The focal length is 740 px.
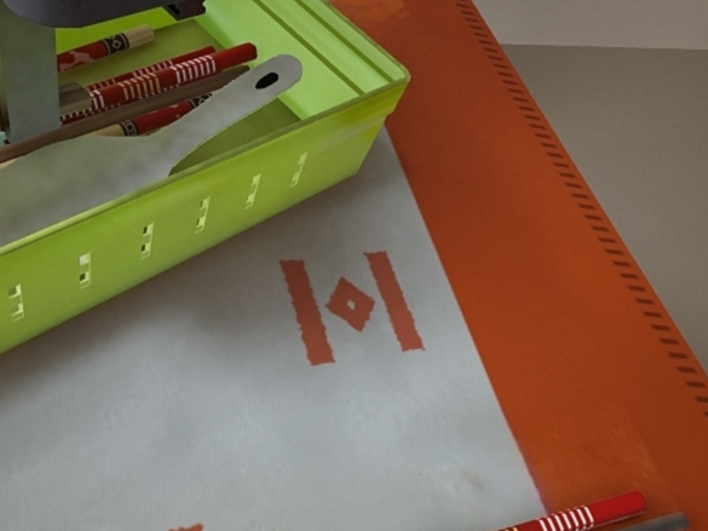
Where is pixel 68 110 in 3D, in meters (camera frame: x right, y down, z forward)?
(-0.090, -0.049, 0.234)

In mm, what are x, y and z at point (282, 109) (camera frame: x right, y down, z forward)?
(-29, -63, 300)

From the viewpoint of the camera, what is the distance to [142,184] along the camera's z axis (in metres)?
0.250

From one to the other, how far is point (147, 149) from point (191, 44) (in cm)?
8.2

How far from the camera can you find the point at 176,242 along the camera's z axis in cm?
23.2

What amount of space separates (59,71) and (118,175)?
0.195ft

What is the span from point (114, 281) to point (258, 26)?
0.422ft

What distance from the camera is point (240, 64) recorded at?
1.021ft

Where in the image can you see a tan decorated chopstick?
(104, 51)

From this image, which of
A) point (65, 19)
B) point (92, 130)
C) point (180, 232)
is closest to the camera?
point (65, 19)

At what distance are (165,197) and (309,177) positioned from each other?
6.8 centimetres

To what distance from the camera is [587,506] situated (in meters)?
0.218

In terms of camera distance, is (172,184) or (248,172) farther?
(248,172)

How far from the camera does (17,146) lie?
246 mm

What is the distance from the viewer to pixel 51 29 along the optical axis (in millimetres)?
198

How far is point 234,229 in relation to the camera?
254mm

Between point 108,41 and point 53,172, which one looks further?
point 108,41

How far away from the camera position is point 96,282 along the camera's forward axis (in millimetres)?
217
